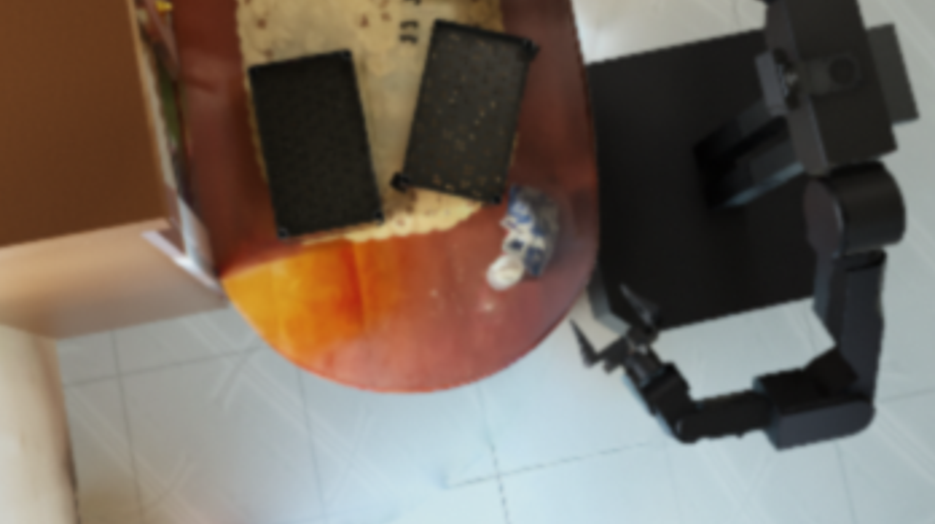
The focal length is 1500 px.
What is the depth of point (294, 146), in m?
2.671
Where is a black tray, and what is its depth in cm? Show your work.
Position in the image: (334, 57)
Edges: (298, 56), (331, 231)
Size in pixels = sqrt((331 - 298)^2 + (231 - 56)^2) = 178 px
True size ≈ 32.0 cm
Depth = focal length * true size / size in pixels = 1500 * 32.0 / 178 = 269.7 cm
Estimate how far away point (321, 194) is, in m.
2.660
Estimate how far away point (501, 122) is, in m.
2.754
